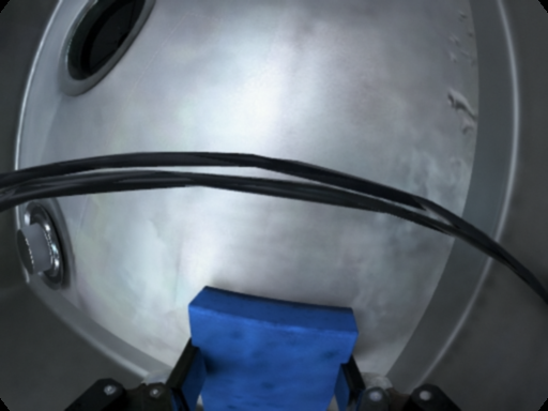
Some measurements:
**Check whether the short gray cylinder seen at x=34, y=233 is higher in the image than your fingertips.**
yes

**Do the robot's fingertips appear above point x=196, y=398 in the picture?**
yes

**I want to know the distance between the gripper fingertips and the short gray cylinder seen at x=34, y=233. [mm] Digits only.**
197

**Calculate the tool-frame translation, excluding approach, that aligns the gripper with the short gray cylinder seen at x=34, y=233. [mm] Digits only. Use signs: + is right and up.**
-189, 53

